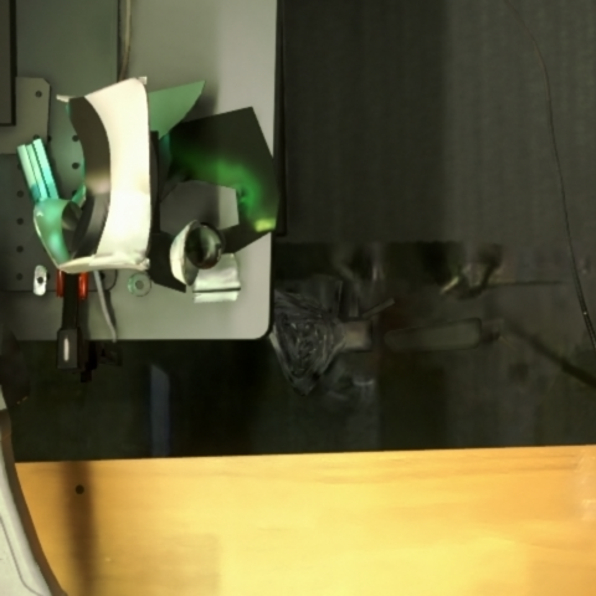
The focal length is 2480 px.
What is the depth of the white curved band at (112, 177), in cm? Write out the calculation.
Real span ~ 16.4 cm
Endpoints: (94, 270), (133, 78)
Apparent span = sqrt((133 - 94)**2 + (270 - 78)**2) = 196 px
Distance = focal length * real span / apparent span = 2480 * 16.4 / 196 = 207.5 cm
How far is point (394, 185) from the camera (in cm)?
309.8
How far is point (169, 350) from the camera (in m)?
3.105
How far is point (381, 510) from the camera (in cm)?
221.3
